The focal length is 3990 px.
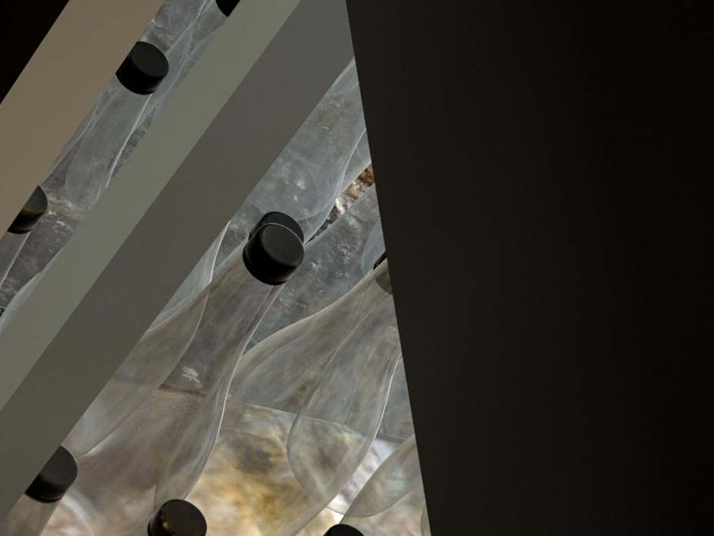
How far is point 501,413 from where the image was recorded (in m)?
1.022

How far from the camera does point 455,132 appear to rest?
1078mm

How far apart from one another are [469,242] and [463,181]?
0.019 metres

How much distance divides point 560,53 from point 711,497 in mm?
157

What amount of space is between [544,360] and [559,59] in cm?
8.2

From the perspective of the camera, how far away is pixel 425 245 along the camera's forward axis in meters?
1.080

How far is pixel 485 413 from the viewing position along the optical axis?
40.54 inches

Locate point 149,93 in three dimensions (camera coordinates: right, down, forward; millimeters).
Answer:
(-127, -107, 2450)

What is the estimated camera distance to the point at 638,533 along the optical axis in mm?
950

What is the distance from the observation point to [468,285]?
3.454 ft

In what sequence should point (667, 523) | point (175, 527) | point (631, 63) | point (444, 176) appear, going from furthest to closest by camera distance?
1. point (175, 527)
2. point (444, 176)
3. point (631, 63)
4. point (667, 523)

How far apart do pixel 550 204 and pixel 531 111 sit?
1.24 inches

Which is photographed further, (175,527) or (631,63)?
(175,527)

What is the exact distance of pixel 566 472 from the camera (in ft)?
3.236

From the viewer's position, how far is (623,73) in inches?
39.54

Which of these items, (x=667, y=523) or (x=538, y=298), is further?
(x=538, y=298)

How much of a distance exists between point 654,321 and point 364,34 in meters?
0.205

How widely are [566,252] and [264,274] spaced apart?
1.132 metres

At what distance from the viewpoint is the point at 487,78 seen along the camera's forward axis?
3.505 feet

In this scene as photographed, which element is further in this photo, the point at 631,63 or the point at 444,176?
the point at 444,176

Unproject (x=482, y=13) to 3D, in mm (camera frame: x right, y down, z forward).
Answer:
(34, -69, 1079)

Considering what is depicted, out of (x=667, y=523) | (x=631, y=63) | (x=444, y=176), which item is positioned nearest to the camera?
(x=667, y=523)

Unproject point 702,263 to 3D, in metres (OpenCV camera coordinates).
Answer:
(0.082, -0.001, 0.951)
